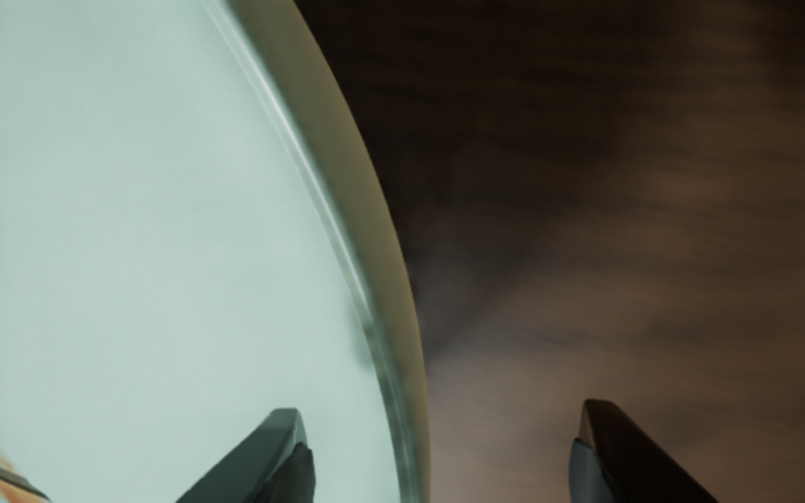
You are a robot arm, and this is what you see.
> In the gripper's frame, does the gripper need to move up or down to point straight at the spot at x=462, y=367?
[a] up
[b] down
b
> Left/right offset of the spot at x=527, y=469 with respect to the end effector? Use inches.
0.6 in to the right
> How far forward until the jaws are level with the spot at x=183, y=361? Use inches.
0.9 in
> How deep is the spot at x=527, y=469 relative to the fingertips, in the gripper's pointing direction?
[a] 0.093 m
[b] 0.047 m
b
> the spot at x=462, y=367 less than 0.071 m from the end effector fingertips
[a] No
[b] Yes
b
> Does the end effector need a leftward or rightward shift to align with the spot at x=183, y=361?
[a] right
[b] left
b
